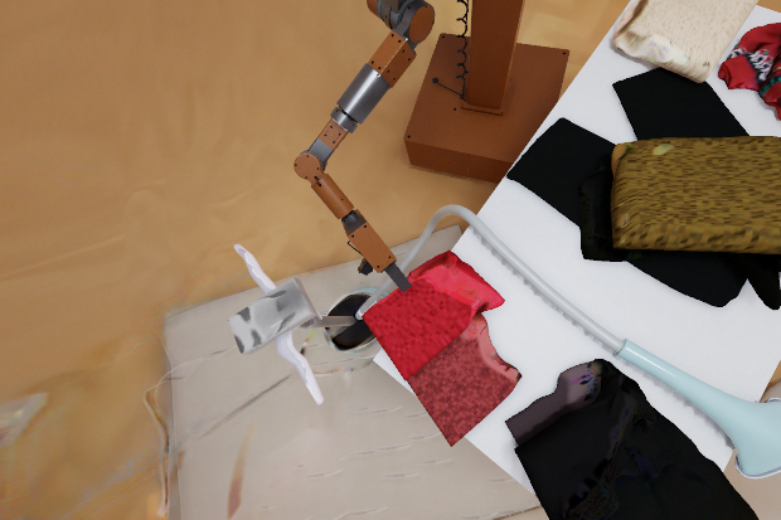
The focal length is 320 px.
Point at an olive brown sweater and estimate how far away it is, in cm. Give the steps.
Position in the image: (653, 195)
Edges: (727, 137), (729, 251)
Size in the image = sqrt((729 - 727)^2 + (251 - 137)^2) = 114 px
Real size ≈ 20.6 cm
Depth = focal length * real size / size in the image = 320 * 20.6 / 114 = 57.8 cm
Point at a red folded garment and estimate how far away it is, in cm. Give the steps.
Position in the image: (417, 335)
Edges: (408, 274), (499, 403)
Size in the image = sqrt((499 - 408)^2 + (403 - 274)^2) = 158 px
Real size ≈ 30.0 cm
Depth = focal length * real size / size in the image = 320 * 30.0 / 158 = 60.8 cm
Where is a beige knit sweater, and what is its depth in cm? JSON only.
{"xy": [682, 6], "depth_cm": 73.9}
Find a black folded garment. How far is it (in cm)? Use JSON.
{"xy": [635, 485], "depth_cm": 49.9}
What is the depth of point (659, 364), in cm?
56.2
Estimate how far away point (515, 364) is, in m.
0.639
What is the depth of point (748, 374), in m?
0.585
